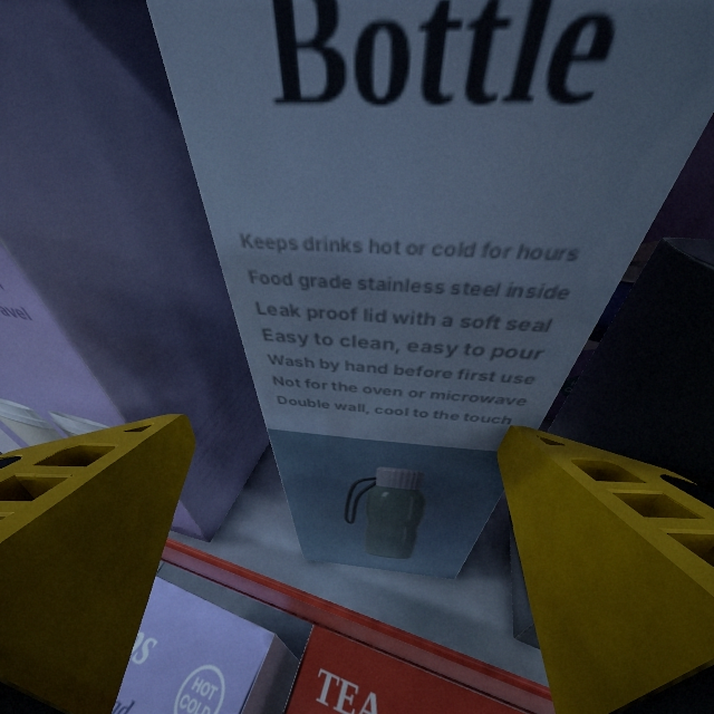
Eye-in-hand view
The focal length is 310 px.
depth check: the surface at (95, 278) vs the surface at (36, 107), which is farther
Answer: the surface at (95, 278)
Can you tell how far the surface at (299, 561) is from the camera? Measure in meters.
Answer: approximately 0.183 meters
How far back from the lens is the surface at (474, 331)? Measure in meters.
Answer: approximately 0.075 meters
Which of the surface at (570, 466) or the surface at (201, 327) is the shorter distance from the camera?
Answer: the surface at (570, 466)
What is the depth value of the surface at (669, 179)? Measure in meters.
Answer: approximately 0.053 meters
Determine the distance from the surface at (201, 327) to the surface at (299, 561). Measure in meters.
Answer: approximately 0.145 meters
